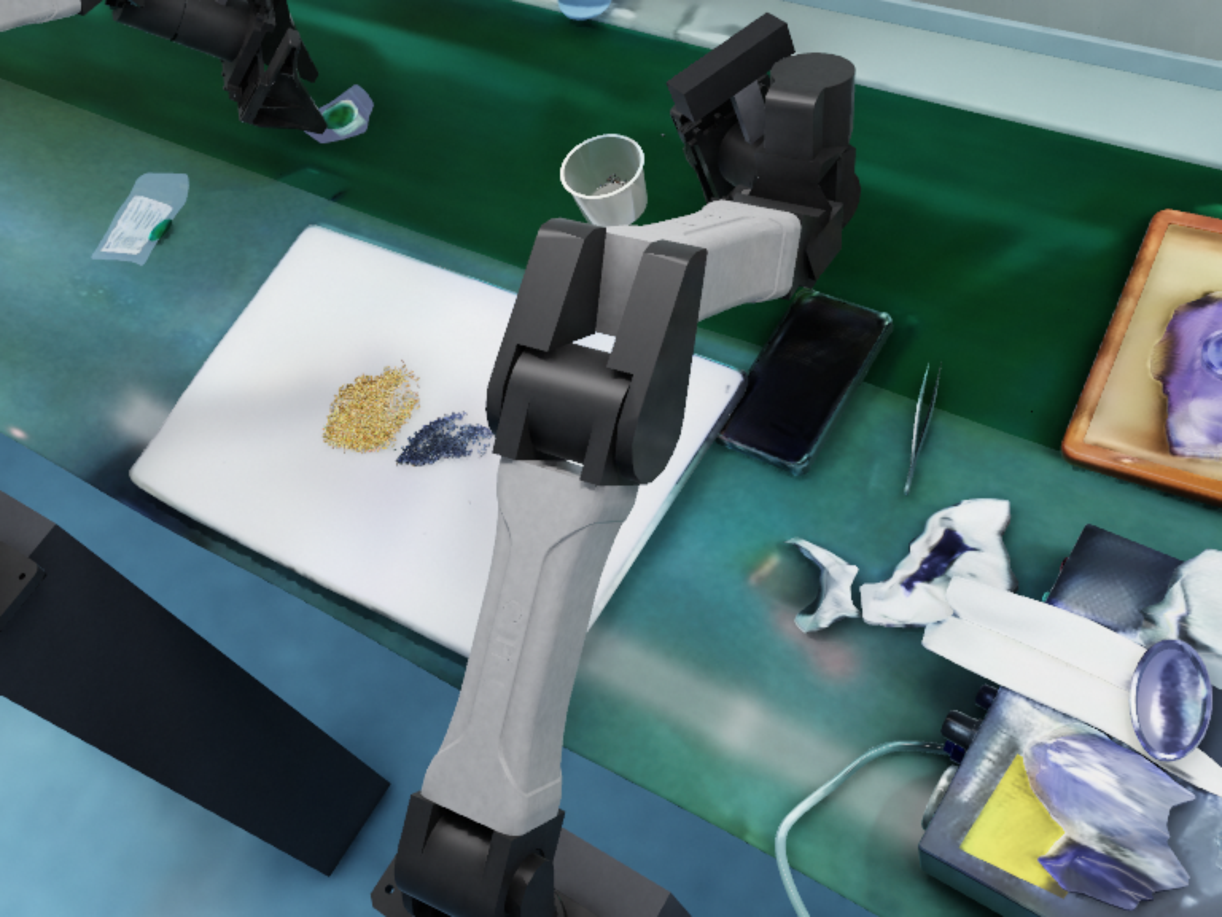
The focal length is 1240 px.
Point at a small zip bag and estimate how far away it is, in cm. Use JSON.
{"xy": [355, 101], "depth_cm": 124.5}
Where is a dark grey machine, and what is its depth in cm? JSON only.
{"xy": [972, 807], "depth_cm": 70.5}
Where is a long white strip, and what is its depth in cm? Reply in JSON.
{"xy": [977, 632], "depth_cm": 75.5}
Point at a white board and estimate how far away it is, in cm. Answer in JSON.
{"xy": [256, 464], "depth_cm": 100.8}
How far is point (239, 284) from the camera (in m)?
1.15
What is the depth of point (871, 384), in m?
0.93
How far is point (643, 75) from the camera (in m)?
1.17
